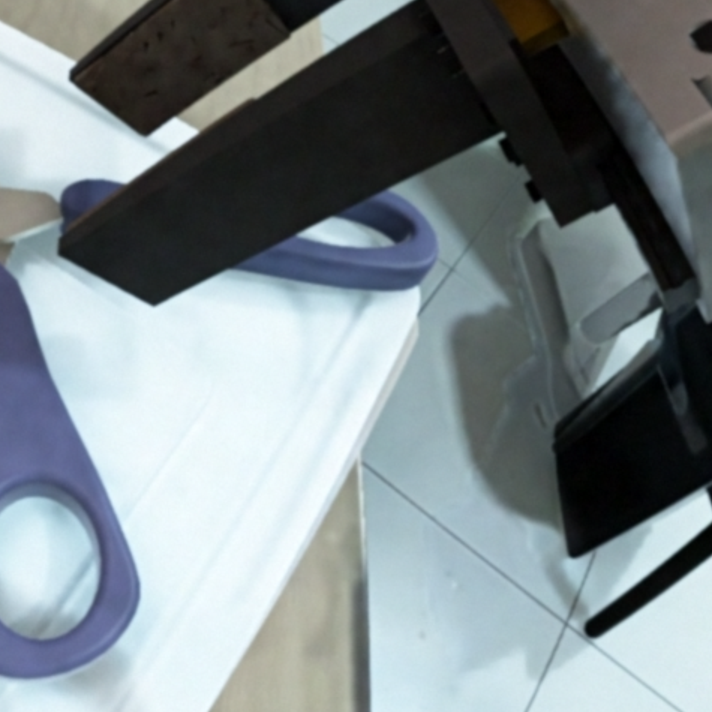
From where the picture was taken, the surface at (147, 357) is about 14.8 centimeters away.
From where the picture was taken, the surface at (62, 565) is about 11.8 centimeters away.
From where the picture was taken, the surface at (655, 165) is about 7.3 centimeters away.
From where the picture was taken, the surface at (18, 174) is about 16.2 centimeters away.
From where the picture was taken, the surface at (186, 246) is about 12.5 centimeters away.
